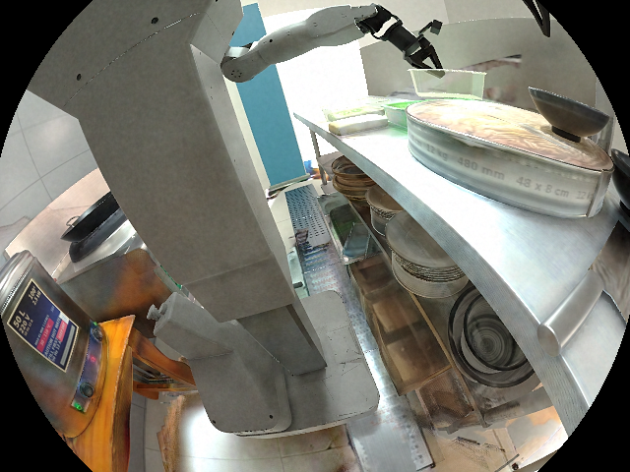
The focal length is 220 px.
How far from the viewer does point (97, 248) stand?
1.572 ft

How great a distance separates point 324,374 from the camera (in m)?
0.621

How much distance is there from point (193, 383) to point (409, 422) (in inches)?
33.09

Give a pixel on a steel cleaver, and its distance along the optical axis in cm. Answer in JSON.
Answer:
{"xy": [544, 330], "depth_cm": 8.9}

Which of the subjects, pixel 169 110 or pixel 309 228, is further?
pixel 309 228

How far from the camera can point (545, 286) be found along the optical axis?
0.124 meters

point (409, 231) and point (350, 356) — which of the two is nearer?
point (409, 231)

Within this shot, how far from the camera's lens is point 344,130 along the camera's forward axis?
1.840ft

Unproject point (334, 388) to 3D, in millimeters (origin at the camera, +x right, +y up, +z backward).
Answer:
(59, -469, -573)

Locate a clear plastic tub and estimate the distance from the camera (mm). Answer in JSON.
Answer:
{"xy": [458, 84], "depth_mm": 303}

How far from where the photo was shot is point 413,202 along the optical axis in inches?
11.45

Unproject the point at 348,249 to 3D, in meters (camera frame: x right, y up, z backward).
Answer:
(0.141, -0.055, -0.918)

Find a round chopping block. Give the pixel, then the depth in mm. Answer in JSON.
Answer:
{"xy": [497, 142], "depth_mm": 193}

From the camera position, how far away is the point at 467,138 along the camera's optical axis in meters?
0.223

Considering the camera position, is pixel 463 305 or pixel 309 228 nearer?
pixel 463 305

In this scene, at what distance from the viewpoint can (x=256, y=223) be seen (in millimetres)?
258

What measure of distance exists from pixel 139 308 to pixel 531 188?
3.002ft

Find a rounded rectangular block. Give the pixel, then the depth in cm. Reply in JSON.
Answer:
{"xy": [374, 123], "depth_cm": 56.2}

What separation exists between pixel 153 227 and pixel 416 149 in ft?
1.389

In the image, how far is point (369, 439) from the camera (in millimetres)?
570

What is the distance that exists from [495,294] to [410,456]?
818 mm
